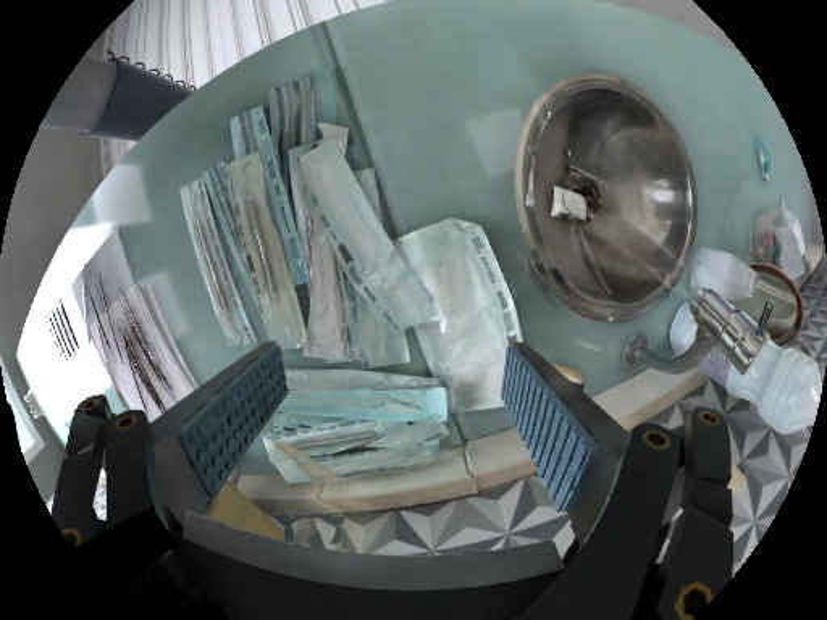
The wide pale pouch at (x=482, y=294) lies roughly 15.4cm from the fingertips.
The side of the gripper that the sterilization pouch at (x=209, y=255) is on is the left.
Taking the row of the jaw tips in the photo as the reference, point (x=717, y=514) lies below it.
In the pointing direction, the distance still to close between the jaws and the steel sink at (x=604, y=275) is 22.9cm.
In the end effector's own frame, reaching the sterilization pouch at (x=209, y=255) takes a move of 20.4cm to the left, 4.4cm up and 13.8cm forward.
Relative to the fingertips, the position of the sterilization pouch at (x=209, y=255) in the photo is higher.
